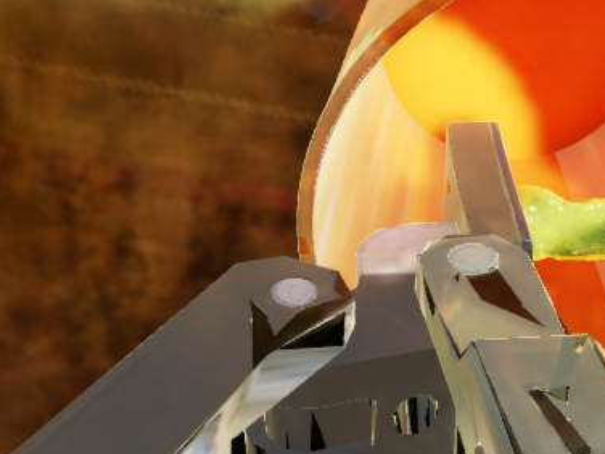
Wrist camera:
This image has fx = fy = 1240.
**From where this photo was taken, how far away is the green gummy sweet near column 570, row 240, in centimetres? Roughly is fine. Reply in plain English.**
The depth of the green gummy sweet near column 570, row 240 is 17 centimetres.

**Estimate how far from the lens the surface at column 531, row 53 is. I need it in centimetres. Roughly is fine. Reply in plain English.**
The estimated depth of the surface at column 531, row 53 from the camera is 23 centimetres.

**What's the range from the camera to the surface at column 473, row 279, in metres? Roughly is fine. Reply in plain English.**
The camera sees the surface at column 473, row 279 at a depth of 0.12 metres.

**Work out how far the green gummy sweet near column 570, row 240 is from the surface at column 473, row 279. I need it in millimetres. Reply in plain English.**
A string stretched from the green gummy sweet near column 570, row 240 to the surface at column 473, row 279 would measure 50 millimetres.

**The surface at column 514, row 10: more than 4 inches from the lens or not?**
Yes

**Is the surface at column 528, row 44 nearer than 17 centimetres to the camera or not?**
No

